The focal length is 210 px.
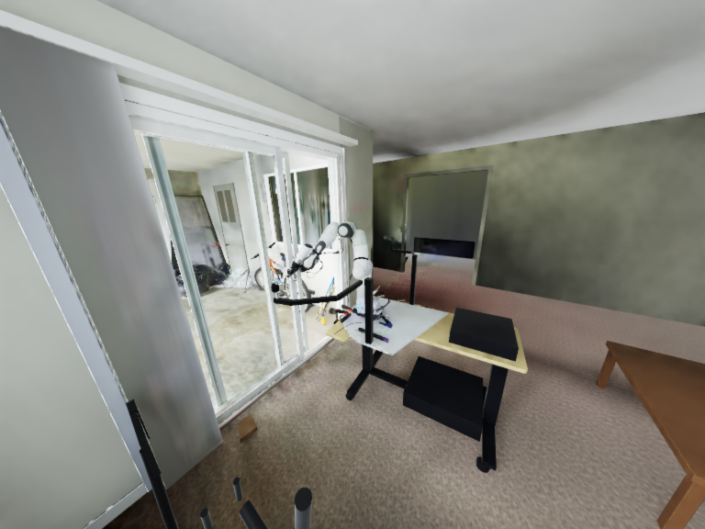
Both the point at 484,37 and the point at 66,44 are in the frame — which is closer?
the point at 66,44

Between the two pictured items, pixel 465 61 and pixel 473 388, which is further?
pixel 473 388

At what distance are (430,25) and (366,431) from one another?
242.9 cm

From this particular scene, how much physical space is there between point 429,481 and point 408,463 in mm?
136

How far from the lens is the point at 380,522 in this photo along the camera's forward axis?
3.522 feet

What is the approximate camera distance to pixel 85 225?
82.7 centimetres

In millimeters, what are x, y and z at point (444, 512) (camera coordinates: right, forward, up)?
(488, 1102, -1310)

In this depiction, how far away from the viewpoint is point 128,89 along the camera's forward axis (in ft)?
3.060

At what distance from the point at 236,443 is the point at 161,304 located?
44.41 inches

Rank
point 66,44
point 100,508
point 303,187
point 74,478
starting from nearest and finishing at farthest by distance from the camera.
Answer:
point 66,44 < point 74,478 < point 100,508 < point 303,187

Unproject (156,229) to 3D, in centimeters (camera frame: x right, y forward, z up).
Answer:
(-93.8, 99.6, 16.9)

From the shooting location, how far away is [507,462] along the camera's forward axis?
1300 mm

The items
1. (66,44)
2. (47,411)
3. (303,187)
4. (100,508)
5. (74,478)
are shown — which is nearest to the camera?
(66,44)

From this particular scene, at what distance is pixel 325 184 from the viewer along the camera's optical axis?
2.815 m

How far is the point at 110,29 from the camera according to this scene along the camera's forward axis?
87.9 centimetres

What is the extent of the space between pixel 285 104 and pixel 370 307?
1.602 meters

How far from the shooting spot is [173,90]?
1022 mm

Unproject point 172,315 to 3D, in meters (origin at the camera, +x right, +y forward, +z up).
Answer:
(-0.948, 1.093, -0.268)

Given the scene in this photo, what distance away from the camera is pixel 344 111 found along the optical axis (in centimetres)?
193.9

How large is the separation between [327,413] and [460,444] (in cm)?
95.5

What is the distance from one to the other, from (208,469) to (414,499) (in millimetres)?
1256

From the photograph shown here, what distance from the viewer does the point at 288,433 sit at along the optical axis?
1504 millimetres
